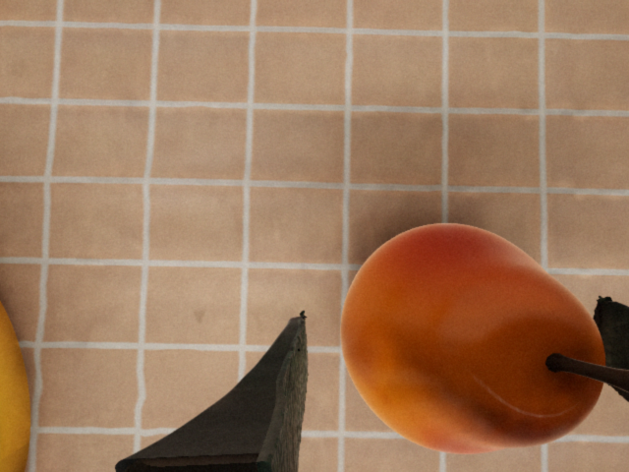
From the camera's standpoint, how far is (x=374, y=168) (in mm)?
164

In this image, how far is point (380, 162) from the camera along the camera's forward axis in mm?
165

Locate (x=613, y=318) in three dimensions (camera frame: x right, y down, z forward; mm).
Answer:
(96, 26, 107)

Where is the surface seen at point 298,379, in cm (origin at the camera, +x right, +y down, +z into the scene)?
(-0.5, 4.0, 9.6)

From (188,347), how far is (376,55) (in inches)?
6.63

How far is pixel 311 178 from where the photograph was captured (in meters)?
0.16

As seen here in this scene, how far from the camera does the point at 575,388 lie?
2.91 inches

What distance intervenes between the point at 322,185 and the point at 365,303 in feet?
0.23

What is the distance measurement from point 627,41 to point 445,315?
0.19 metres

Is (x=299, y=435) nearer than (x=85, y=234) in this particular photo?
Yes

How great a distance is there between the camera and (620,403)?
6.18 inches

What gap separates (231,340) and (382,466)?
92 millimetres

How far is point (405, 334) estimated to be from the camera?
0.310 ft

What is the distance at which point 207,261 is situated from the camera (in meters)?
0.16

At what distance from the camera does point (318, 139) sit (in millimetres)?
166

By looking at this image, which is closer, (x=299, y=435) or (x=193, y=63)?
(x=299, y=435)

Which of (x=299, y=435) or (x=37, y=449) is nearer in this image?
(x=299, y=435)
